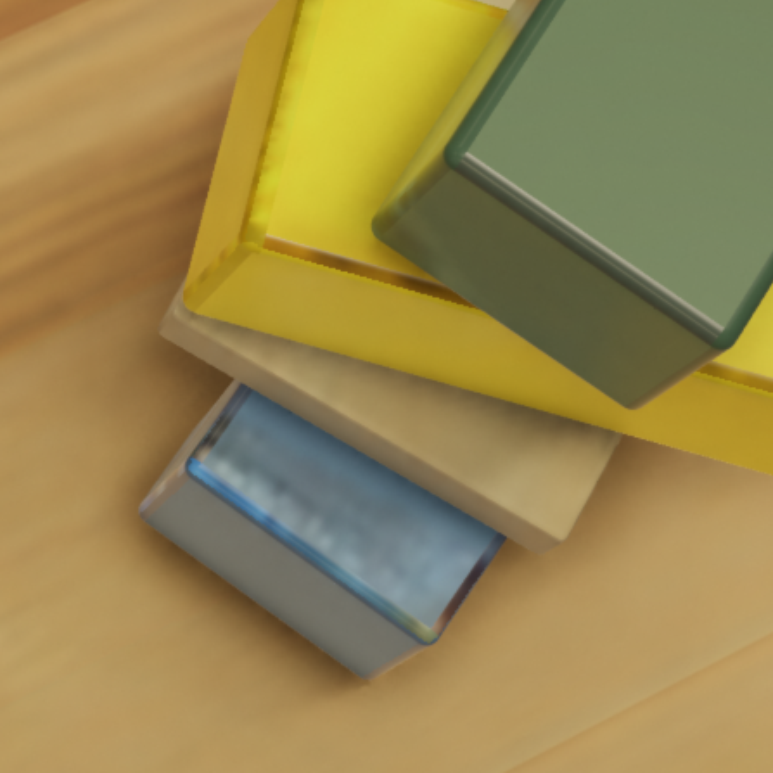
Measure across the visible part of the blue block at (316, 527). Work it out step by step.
Actual span ≈ 3.1 cm
Opposite edges: (187, 439), (451, 619)
Span in the image = √((451 - 187)² + (619 - 439)²) = 320 px
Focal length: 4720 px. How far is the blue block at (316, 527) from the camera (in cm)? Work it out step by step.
Depth = focal length · actual span / span in the image = 4720 · 3.1 / 320 = 45.7 cm
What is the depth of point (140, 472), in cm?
47.5
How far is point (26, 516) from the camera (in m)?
0.471
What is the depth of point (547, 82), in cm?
38.9
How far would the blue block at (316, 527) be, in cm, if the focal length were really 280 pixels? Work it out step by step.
Depth = focal length · actual span / span in the image = 280 · 3.1 / 320 = 2.7 cm
